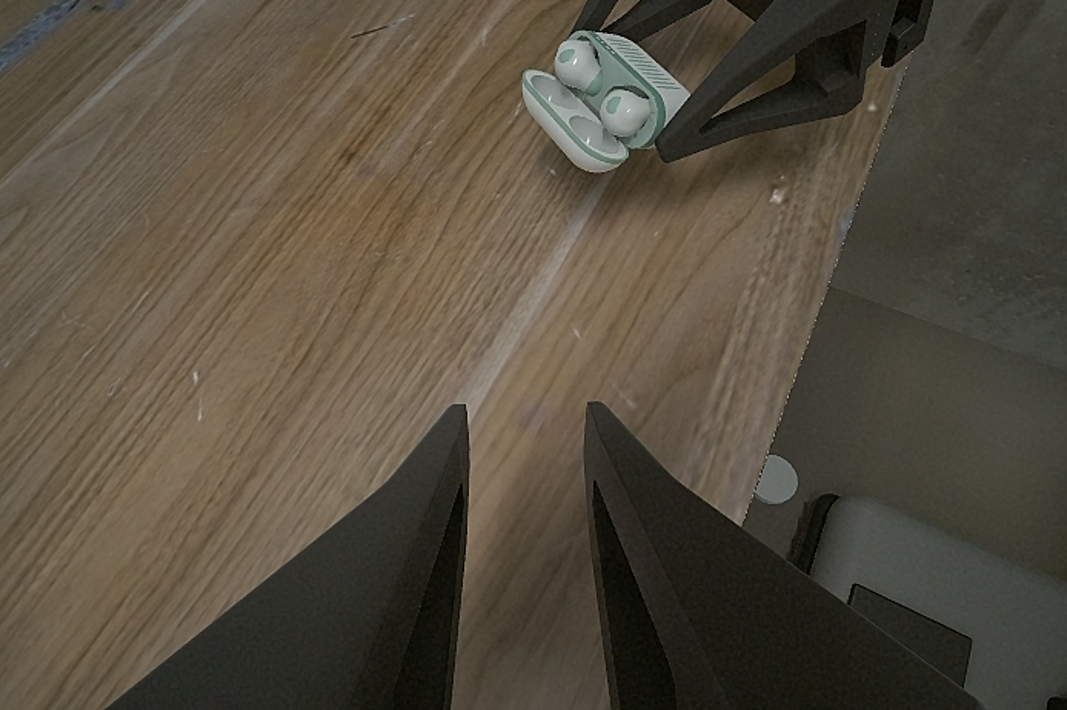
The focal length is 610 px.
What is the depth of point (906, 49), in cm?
22.5
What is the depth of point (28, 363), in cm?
26.6
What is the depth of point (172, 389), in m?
0.256
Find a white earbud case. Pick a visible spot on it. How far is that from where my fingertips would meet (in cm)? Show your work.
Where the fingertips would meet: pixel (526, 427), depth ≈ 11.8 cm
White earbud case: pixel (578, 112), depth ≈ 23.5 cm
Forward = object depth - fingertip depth = 23.5 - 11.8 = 11.7 cm
Right of the fingertips ≈ 1.9 cm
Down from the fingertips ≈ -10.5 cm
Total distance = √(forward² + right² + down²) = √(11.7² + 1.9² + (-10.5)²) = 15.8 cm
